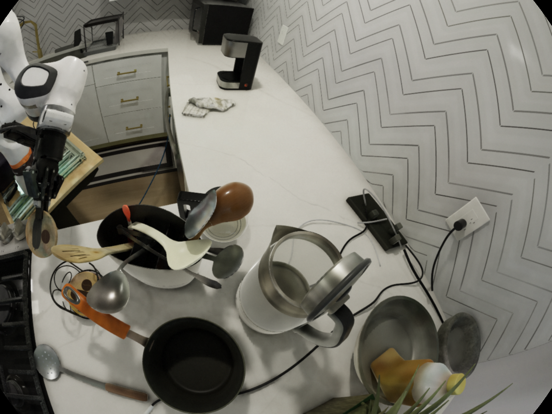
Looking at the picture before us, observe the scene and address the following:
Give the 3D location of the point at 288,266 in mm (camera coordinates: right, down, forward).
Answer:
(27, 130, 483)

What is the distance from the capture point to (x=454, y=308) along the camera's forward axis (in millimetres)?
536

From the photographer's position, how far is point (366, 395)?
294 mm

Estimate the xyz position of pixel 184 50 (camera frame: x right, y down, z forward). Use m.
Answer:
(-0.615, -1.052, 1.189)

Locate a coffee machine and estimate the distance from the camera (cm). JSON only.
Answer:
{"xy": [252, 46], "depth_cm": 80.4}

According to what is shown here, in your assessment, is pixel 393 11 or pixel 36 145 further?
pixel 393 11

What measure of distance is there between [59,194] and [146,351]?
82.4 cm

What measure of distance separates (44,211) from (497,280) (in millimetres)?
1129

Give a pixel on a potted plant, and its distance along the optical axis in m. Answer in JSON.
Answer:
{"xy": [362, 405], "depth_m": 0.269}

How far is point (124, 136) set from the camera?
160.7cm

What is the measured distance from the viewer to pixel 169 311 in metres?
0.412

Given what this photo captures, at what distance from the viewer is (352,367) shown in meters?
0.431

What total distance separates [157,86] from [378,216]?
5.619ft

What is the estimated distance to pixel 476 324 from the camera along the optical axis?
44.7 centimetres

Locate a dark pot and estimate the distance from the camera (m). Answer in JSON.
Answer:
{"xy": [195, 360], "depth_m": 0.367}

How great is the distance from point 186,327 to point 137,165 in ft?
5.650

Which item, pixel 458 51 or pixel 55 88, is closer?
pixel 55 88

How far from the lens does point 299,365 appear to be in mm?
414

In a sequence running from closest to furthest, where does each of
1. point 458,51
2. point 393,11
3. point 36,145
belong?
point 36,145
point 458,51
point 393,11

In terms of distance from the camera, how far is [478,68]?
34.6cm

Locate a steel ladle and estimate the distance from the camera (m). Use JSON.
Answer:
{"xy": [113, 300], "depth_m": 0.239}

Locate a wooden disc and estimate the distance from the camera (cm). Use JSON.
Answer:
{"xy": [41, 231], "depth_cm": 28.7}

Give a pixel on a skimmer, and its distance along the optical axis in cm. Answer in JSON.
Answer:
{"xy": [120, 391], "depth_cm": 26.8}
